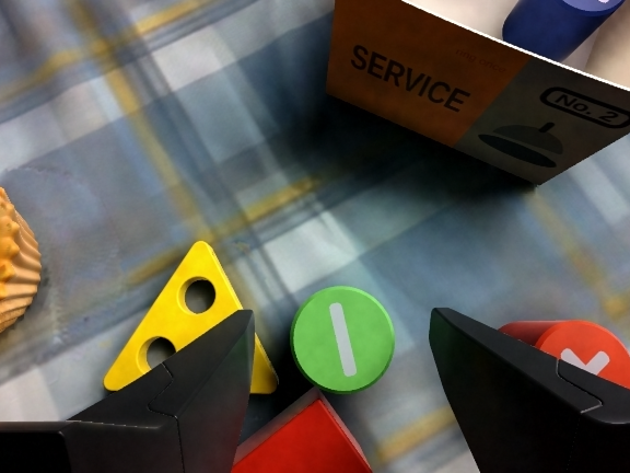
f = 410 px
<question>In this image, which is closer: the green cylinder at (328, 350) or the spot at (10, 4)?
Options: the spot at (10, 4) | the green cylinder at (328, 350)</question>
<answer>the green cylinder at (328, 350)</answer>
<question>Is the spot at (599, 140) set back farther from the camera than the spot at (415, 315)?
Options: Yes | No</question>
<answer>No</answer>
<question>depth from camera for the spot at (588, 349)
Options: 0.111 m | 0.169 m | 0.392 m | 0.258 m</question>
<answer>0.111 m</answer>
